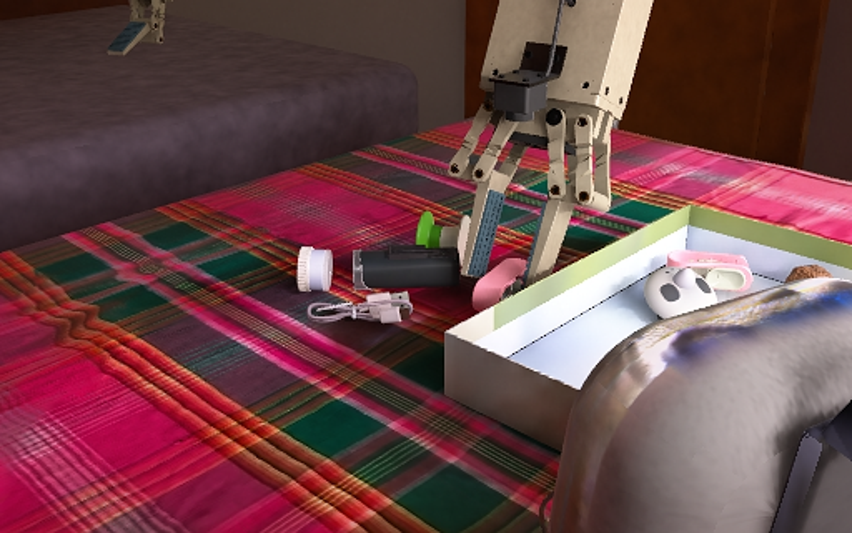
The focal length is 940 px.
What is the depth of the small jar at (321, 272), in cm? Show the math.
Actual span: about 2.5 cm
Edge pixels: (321, 249), (321, 289)
Span in pixels = 289 - 249 = 40 px
Depth = focal length * actual span / span in pixels = 940 * 2.5 / 40 = 58.8 cm
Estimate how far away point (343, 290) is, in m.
0.609
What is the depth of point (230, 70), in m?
2.250
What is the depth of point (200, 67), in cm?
228.6
